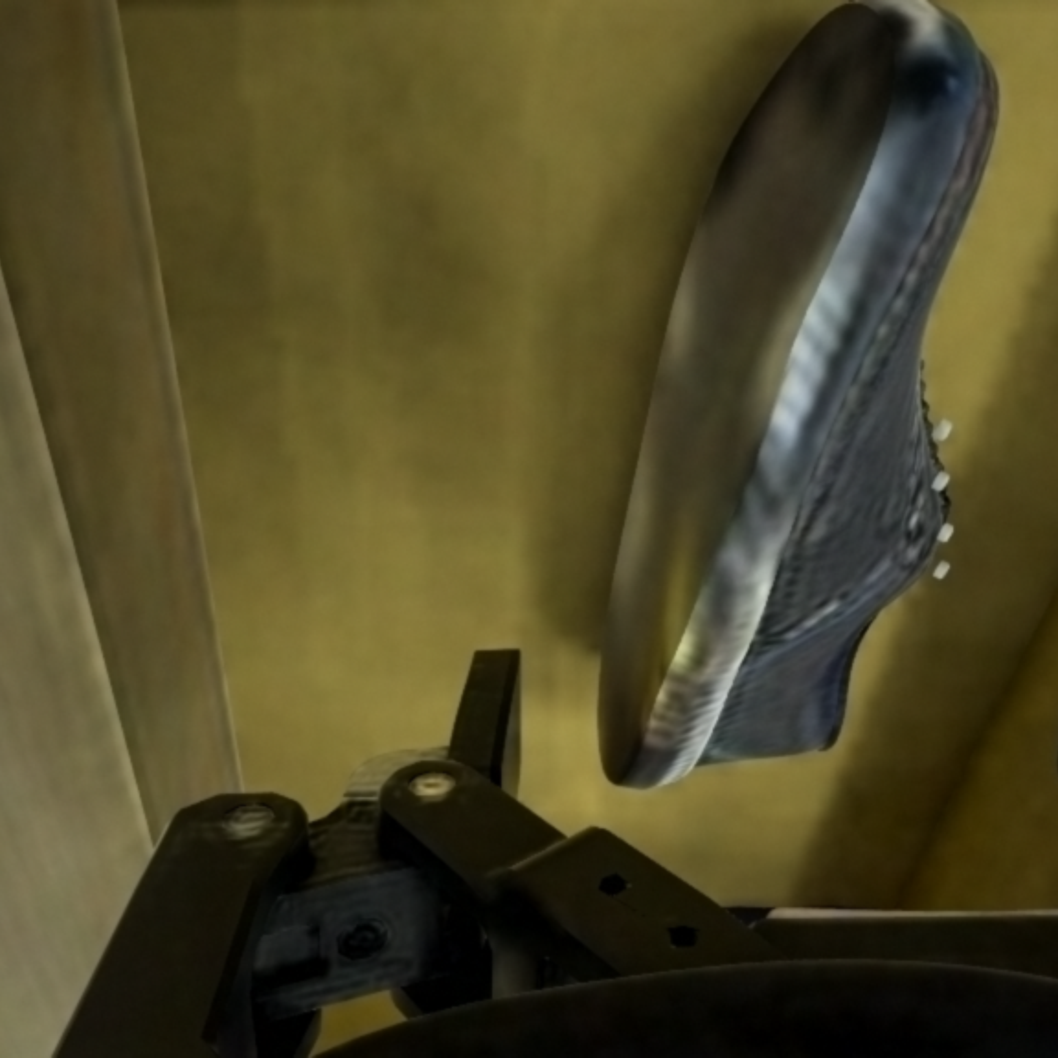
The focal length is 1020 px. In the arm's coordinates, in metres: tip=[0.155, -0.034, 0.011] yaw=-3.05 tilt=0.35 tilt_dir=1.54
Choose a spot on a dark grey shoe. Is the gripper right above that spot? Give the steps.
Dark grey shoe: pixel (739, 461)
Where the gripper would land: (756, 501)
Gap right in the picture ≈ -0.003 m
Gap up in the picture ≈ 0.003 m
Picture right, in the arm's axes = (cos(yaw), sin(yaw)) = (cos(-3.05), sin(-3.05)) = (-0.996, -0.091)
Picture up, in the arm's axes = (-sin(yaw), cos(yaw)) = (0.091, -0.996)
Move = gap right × picture right + gap up × picture up = -0.003 × (-0.996, -0.091) + 0.003 × (0.091, -0.996) = (0.003, -0.003) m
Target = tip + move = (0.155, -0.034) + (0.003, -0.003) = (0.158, -0.037) m
Length of the move = √(0.003² + (-0.003)²) = 0.004 m
Lined up (within 0.02 m)? 0.004 < 0.02, so yes
